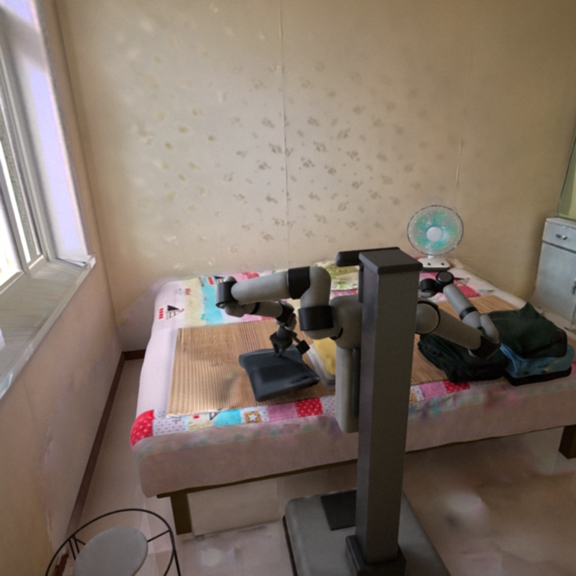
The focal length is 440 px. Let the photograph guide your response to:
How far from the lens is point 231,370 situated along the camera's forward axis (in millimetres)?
1854

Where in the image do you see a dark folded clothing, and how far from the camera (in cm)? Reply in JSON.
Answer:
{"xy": [425, 346], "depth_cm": 186.9}

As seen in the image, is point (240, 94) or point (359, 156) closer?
point (240, 94)

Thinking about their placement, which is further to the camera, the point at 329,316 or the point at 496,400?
the point at 496,400

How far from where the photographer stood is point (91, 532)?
1.754 metres

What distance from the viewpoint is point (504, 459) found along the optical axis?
2061mm

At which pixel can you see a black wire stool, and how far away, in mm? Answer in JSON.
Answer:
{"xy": [73, 537], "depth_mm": 1302}

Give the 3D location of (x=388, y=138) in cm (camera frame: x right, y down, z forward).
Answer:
(65.6, -98.0, 284.4)

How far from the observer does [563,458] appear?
6.761 ft

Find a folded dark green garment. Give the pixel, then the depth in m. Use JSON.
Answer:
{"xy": [523, 328], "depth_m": 1.681}

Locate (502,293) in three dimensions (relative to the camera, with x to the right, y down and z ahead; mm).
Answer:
(1237, 34, 2508)

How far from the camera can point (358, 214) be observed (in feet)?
9.800

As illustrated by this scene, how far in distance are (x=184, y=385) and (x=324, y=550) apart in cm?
78.2

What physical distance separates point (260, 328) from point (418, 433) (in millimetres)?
904

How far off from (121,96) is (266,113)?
2.750ft

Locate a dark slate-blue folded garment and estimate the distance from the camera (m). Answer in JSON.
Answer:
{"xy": [279, 373], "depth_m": 1.613}

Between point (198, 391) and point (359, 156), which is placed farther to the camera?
point (359, 156)

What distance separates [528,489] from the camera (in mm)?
1894

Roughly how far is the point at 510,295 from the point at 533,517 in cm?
117.1

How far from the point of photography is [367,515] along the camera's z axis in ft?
4.072

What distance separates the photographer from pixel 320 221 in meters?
2.955
